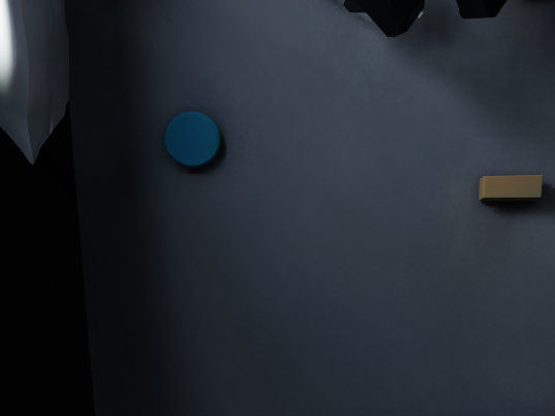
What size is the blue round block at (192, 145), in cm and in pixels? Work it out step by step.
True span ≈ 5.6 cm
Edge pixels: (192, 111), (192, 167)
Apparent span = 167 - 111 = 56 px
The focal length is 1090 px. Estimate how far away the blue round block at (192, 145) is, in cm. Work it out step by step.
Distance = focal length · true span / apparent span = 1090 · 5.6 / 56 = 109.0 cm
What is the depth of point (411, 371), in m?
1.085
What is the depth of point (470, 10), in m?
0.985
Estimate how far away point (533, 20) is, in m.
1.101
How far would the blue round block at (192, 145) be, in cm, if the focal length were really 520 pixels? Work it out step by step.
Distance = focal length · true span / apparent span = 520 · 5.6 / 56 = 52.0 cm
